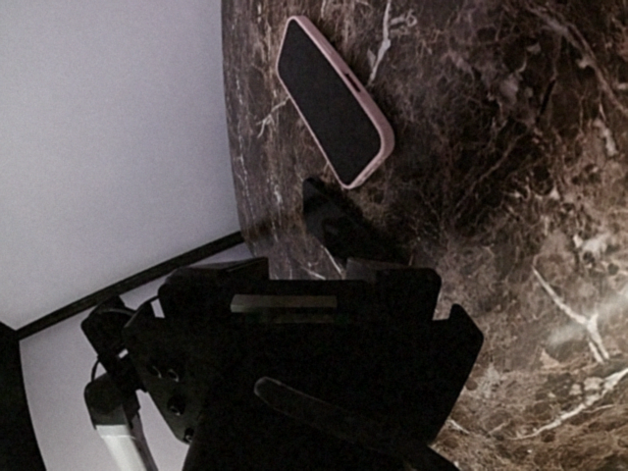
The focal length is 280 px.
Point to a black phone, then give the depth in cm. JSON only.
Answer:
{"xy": [330, 103], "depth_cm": 19.8}

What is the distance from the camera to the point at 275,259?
579mm

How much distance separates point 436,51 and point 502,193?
0.083 meters

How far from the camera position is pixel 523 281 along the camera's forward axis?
12.3cm

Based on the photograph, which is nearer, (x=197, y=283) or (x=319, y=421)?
(x=319, y=421)

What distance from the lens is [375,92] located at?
0.170m

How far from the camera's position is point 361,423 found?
28mm

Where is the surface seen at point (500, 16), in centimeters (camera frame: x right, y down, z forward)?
(8.3, -9.7, 7.7)

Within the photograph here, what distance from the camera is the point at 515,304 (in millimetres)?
131

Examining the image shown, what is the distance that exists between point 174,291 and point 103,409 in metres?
0.333

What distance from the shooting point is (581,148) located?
0.244 feet

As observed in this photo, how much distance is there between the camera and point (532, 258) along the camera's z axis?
0.114 meters

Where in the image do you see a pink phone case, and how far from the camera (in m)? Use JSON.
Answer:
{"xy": [369, 106], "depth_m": 0.167}

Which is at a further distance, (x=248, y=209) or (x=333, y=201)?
(x=248, y=209)

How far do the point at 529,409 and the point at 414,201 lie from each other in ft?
0.582

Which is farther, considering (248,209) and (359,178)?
(248,209)

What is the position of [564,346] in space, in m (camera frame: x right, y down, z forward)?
(0.139, 0.062, 0.103)

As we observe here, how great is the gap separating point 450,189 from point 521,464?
0.252 m

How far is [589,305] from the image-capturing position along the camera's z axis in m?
0.087
